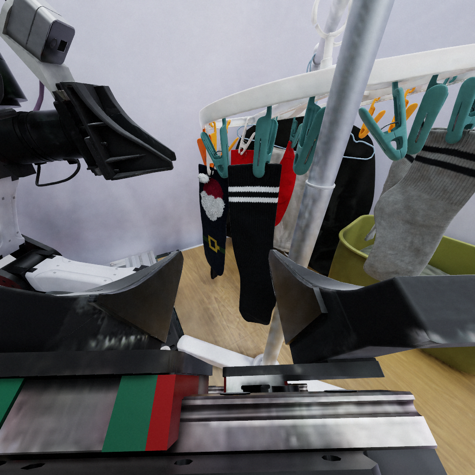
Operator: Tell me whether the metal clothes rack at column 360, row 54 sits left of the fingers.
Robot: no
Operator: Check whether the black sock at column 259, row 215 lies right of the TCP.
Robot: yes
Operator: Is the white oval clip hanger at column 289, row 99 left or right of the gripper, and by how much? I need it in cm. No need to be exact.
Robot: It comes to 6 cm to the right.
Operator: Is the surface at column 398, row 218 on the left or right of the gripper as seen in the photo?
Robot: Pretty sure it's right.
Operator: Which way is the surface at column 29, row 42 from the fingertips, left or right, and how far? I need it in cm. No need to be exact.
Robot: About 18 cm to the left, I think.
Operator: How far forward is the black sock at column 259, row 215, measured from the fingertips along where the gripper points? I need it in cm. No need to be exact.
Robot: Looks like 9 cm.
